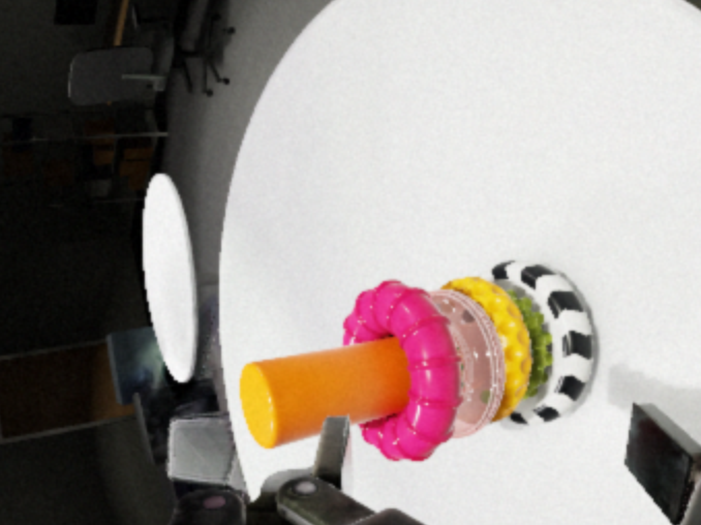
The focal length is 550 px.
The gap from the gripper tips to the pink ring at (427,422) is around 0.087 m.
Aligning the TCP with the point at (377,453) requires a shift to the left.
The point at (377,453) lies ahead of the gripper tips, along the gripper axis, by 0.325 m.
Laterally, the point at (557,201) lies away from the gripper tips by 0.075 m right.
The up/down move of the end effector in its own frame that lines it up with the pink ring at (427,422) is 0.035 m down.
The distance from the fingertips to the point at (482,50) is 0.282 m.
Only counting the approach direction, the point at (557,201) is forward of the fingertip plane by 0.170 m.
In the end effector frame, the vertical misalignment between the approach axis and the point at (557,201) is 0.066 m up.
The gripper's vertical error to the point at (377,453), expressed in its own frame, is 0.182 m down.
